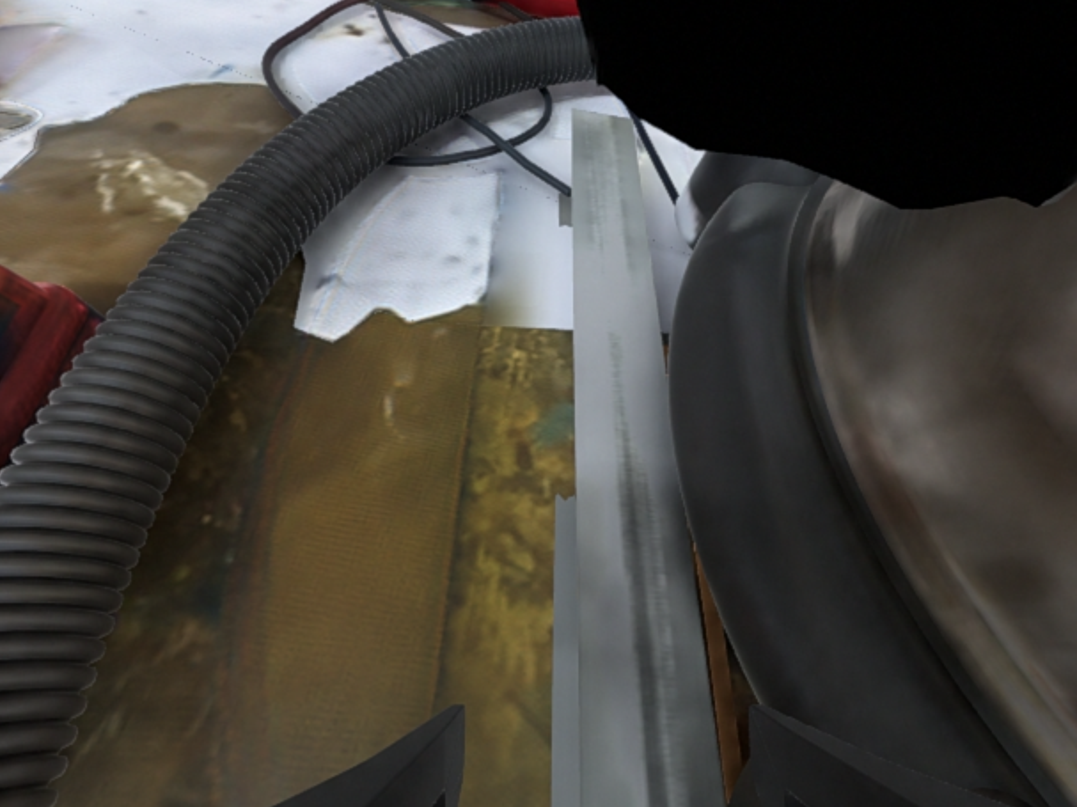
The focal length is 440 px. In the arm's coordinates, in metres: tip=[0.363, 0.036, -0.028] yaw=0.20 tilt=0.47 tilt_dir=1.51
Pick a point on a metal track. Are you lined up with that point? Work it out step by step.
Metal track: pixel (628, 701)
Spot straight below the gripper: (592, 722)
Offset right in the image ~ 0.009 m
Offset up in the image ~ 0.003 m
Image right, in the arm's axes = (cos(yaw), sin(yaw)) = (cos(0.20), sin(0.20)) = (0.980, 0.199)
Image up, in the arm's axes = (-sin(yaw), cos(yaw)) = (-0.199, 0.980)
Move = offset right * image right + offset up * image up = 0.009 * (0.980, 0.199) + 0.003 * (-0.199, 0.980) = (0.008, 0.005) m
Goal = tip + move = (0.363, 0.036) + (0.008, 0.005) = (0.371, 0.041) m
Length of the move = sqrt(0.008**2 + 0.005**2) = 0.009 m
Lined up (within 0.02 m)? 0.009 < 0.02, so yes
